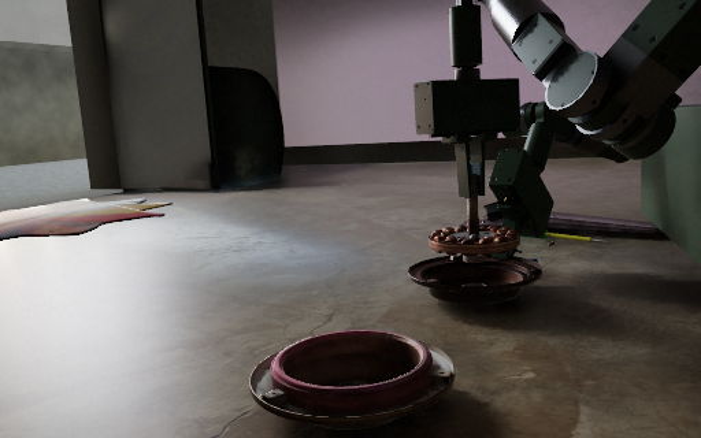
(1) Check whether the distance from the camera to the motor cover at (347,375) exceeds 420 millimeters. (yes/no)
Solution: Yes.
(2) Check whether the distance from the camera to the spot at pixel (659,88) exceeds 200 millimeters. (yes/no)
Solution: Yes.
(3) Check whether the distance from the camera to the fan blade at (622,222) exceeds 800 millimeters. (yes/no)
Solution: Yes.
